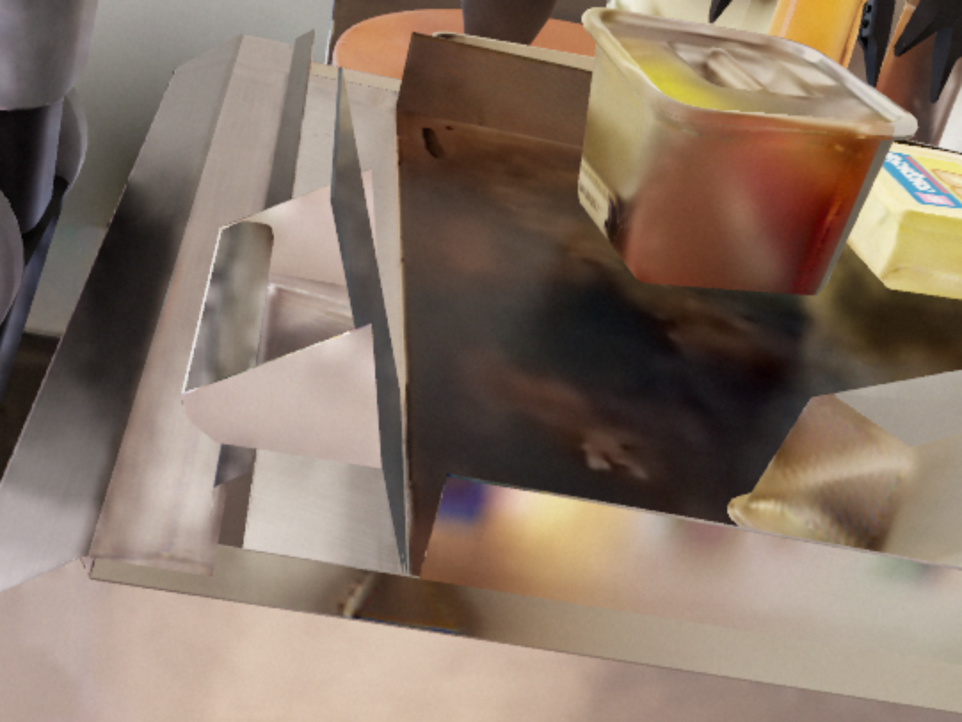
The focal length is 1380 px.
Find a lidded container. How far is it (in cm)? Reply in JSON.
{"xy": [637, 175], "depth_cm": 76.4}
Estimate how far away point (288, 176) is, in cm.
70.3
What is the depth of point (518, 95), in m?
0.962
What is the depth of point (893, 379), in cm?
75.0
